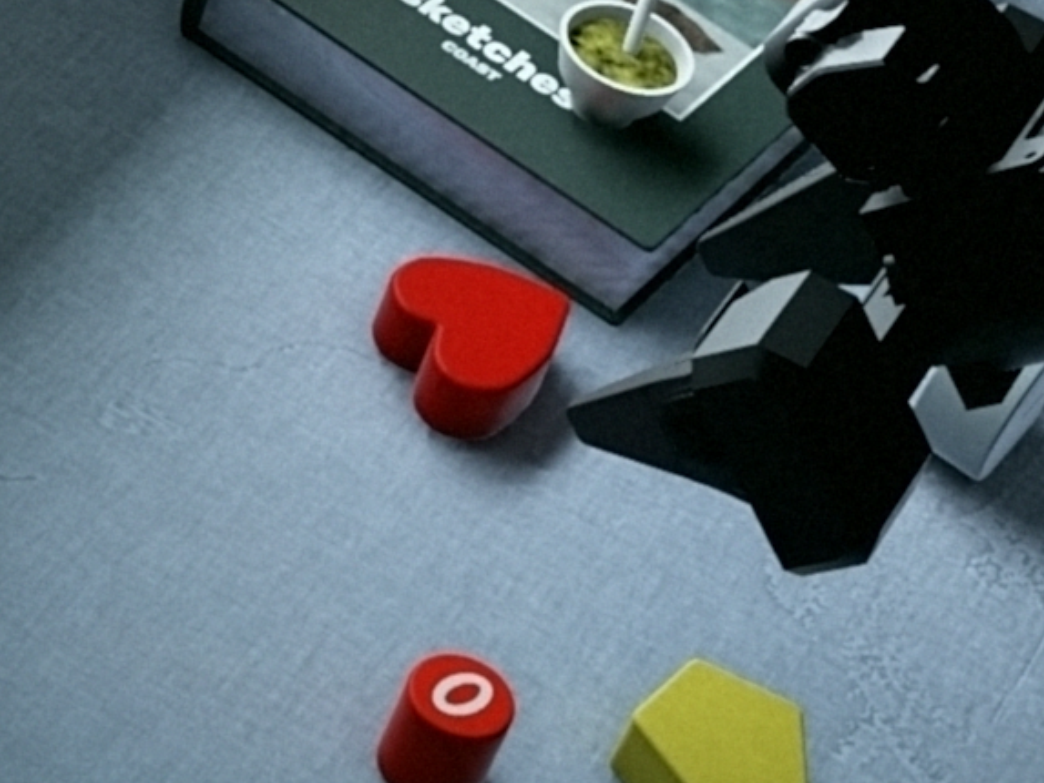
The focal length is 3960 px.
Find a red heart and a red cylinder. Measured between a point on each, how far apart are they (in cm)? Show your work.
Red heart: pixel (430, 330), depth ≈ 109.4 cm
Red cylinder: pixel (465, 732), depth ≈ 97.4 cm
Difference across the image ≈ 9.9 cm
Depth difference = 109.4 − 97.4 = 12.0 cm
Distance = √(difference across the image² + depth difference²) = √(9.9² + 12.0²) = 15.6 cm
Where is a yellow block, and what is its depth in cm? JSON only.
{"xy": [716, 740], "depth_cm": 101.2}
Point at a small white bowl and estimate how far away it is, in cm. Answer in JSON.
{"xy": [627, 51], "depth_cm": 115.6}
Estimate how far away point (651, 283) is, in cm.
116.4
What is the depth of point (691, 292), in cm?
117.2
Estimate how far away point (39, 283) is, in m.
1.085
